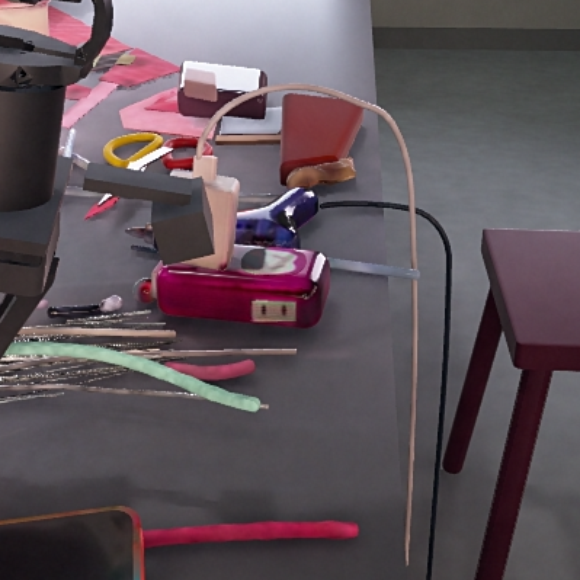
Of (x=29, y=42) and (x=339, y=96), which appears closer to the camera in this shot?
(x=29, y=42)

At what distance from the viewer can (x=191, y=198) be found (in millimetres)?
426

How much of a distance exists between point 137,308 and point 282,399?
14.3cm

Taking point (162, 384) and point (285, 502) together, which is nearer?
point (285, 502)

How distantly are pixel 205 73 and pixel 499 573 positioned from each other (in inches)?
29.56

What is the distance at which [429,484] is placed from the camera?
1581 millimetres

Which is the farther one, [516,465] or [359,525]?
[516,465]

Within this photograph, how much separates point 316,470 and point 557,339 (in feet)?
2.32

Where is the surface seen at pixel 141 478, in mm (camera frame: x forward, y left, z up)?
(464, 73, -93)

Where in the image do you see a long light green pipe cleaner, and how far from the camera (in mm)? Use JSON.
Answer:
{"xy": [39, 348], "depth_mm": 454}

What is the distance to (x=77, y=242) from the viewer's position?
0.71 m

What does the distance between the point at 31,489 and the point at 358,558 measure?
0.16 metres

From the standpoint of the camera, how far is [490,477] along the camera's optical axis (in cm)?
160.0

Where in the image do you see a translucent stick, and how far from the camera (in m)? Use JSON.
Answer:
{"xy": [349, 265], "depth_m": 0.666}

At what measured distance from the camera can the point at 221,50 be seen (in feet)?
4.21

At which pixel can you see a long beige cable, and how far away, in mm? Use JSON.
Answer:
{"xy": [199, 150], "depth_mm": 570}

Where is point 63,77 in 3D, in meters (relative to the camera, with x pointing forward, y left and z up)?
(0.379, 0.094, 0.088)

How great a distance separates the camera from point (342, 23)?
144.1cm

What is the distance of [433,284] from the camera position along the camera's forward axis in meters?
2.23

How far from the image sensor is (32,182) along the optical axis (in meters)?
0.40

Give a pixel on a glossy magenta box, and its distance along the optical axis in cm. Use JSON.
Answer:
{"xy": [287, 297], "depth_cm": 57.6}
